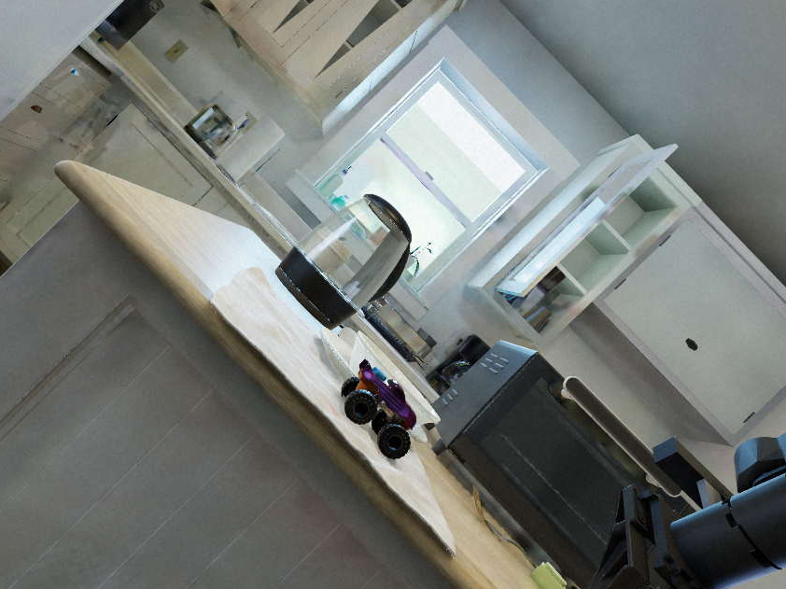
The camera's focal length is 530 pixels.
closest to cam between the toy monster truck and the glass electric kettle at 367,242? The toy monster truck
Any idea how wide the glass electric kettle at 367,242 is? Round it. 20 centimeters
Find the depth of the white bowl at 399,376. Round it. 67 centimeters
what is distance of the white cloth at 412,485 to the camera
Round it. 43 centimeters
